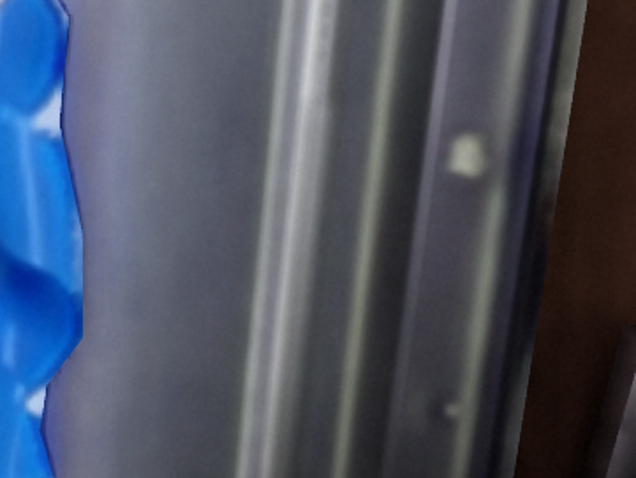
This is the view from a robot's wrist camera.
Find which of the spot at pixel (x=2, y=371) and the spot at pixel (x=318, y=323) lies farther from the camera. Answer in a sentence.
The spot at pixel (x=2, y=371) is further away.
Could you estimate how far the blue tape scrap near (x=13, y=224) is from the camera? Tell me briefly.
Approximately 13.7 cm.
Range to the spot at pixel (x=74, y=43)? Answer in a sentence.
It's roughly 13.4 cm from the lens.
How far off is the spot at pixel (x=36, y=48) from whoever took this picture? Tell me briefly.
Roughly 13.4 cm.
Compute the depth of the spot at pixel (x=478, y=203) in camera coordinates. Tell me briefly.
Depth: 11.1 cm.
If I'm looking through this camera, how far away is the spot at pixel (x=229, y=82)? Tell me briefly.
Somewhere near 12.2 cm.
how far apart the blue tape scrap near (x=13, y=224) and the spot at pixel (x=229, y=82)
Answer in a sentence.
It's about 3.0 cm.
i need the depth for the spot at pixel (x=125, y=336)
Tell me briefly.
13.5 cm or so.
